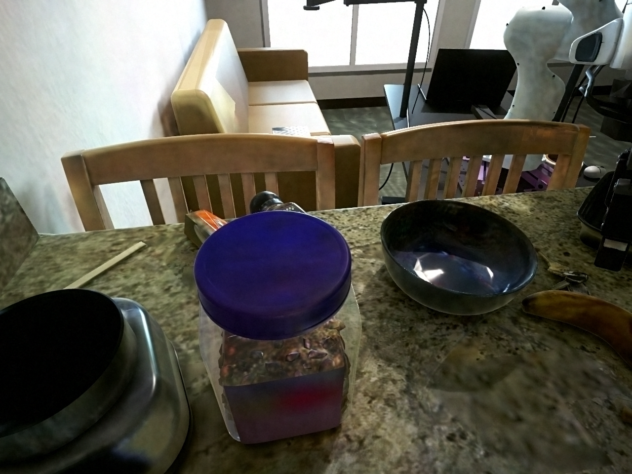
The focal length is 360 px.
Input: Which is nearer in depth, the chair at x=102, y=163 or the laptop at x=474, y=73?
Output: Of the chair at x=102, y=163 and the laptop at x=474, y=73, the camera is closer to the chair.
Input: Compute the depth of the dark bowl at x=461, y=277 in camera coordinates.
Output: Relative to the camera, the dark bowl at x=461, y=277 sits at a depth of 47.3 cm.
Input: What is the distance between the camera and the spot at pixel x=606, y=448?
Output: The camera's distance to the spot at pixel x=606, y=448 comes out to 32.3 cm.
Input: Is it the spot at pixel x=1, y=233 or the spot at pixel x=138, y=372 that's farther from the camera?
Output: Between the spot at pixel x=1, y=233 and the spot at pixel x=138, y=372, the greater distance from the camera belongs to the spot at pixel x=1, y=233.
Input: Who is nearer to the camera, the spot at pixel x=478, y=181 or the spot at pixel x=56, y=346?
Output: Out of the spot at pixel x=478, y=181 and the spot at pixel x=56, y=346, closest to the camera is the spot at pixel x=56, y=346.
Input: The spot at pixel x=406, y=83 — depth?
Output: Judging by eye, the spot at pixel x=406, y=83 is 144.0 cm from the camera.
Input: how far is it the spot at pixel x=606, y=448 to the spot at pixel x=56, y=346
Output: The distance of the spot at pixel x=606, y=448 from the spot at pixel x=56, y=346 is about 47.0 cm.
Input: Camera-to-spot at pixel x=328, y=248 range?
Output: The spot at pixel x=328, y=248 sits 26.9 cm from the camera.
